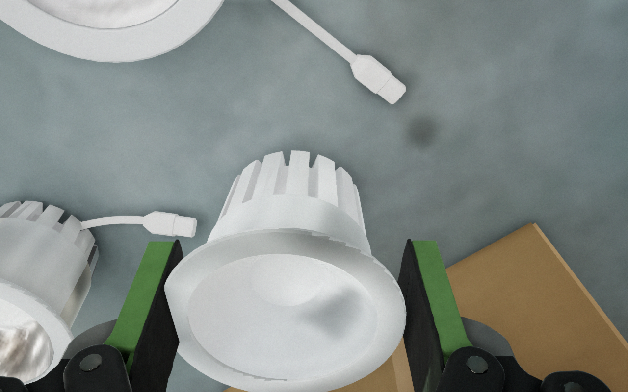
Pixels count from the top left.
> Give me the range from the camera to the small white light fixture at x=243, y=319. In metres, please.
0.15
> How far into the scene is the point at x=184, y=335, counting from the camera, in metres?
0.13
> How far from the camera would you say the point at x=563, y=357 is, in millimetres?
158
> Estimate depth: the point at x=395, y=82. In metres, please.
0.17
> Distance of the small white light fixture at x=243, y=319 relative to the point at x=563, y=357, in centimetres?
11
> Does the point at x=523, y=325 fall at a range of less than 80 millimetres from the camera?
No.
